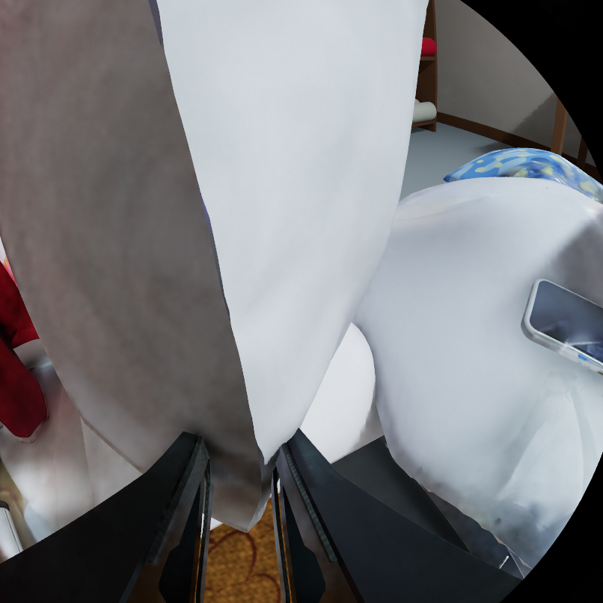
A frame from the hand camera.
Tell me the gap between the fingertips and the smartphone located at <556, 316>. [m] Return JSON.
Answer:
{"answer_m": 0.245}
